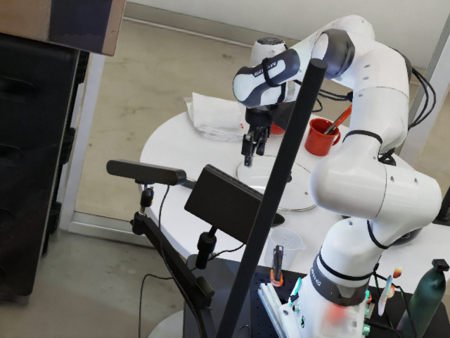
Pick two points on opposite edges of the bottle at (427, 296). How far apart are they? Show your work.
Real size ≈ 5.8 cm
Endpoints: (414, 290), (439, 303)
Apparent size = √((439 - 414)² + (303 - 290)²) = 28 px
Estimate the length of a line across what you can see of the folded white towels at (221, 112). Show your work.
Real size ≈ 14.3 cm
Endpoints: (192, 108), (241, 115)
Apparent size = √((241 - 192)² + (115 - 108)²) = 49 px
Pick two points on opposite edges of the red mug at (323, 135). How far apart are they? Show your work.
Real size ≈ 11.3 cm
Endpoints: (318, 156), (327, 120)
Apparent size = √((327 - 318)² + (156 - 120)²) = 37 px
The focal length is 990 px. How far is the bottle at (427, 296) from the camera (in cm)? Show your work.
Distance from the camera = focal length · real size / apparent size = 990 · 5.8 / 28 = 205.1 cm
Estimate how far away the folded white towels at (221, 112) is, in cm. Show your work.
Distance from the camera = focal length · real size / apparent size = 990 · 14.3 / 49 = 288.9 cm
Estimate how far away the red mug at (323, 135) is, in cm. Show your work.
Distance from the camera = focal length · real size / apparent size = 990 · 11.3 / 37 = 302.4 cm
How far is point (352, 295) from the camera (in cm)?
191.8
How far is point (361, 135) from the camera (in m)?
1.847
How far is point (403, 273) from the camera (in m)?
2.556
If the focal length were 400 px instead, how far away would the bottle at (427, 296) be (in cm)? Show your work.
Distance from the camera = focal length · real size / apparent size = 400 · 5.8 / 28 = 82.9 cm
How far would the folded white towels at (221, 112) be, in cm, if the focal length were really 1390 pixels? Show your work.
Distance from the camera = focal length · real size / apparent size = 1390 · 14.3 / 49 = 405.7 cm
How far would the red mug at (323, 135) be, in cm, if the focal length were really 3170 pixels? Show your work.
Distance from the camera = focal length · real size / apparent size = 3170 · 11.3 / 37 = 968.1 cm
